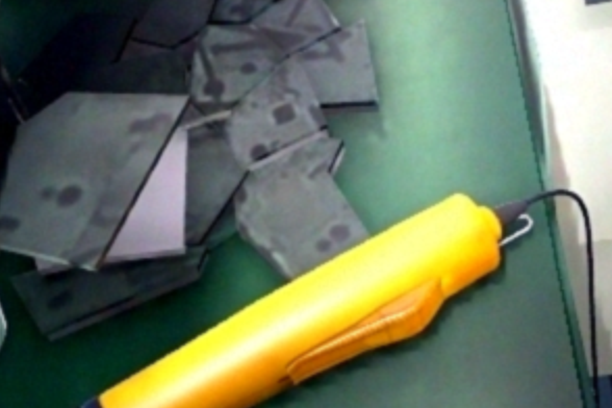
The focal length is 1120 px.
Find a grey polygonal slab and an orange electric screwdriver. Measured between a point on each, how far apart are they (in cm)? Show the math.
Grey polygonal slab: pixel (107, 144), depth ~ 40.7 cm
Orange electric screwdriver: pixel (315, 309), depth ~ 43.5 cm
Difference across the image ~ 9.6 cm
Depth difference = 43.5 - 40.7 = 2.8 cm
Straight-line distance = sqrt(difference across the image**2 + depth difference**2) = sqrt(9.6**2 + 2.8**2) = 10.0 cm
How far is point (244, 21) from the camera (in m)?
0.596
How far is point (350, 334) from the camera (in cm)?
43.7
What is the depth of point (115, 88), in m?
0.562
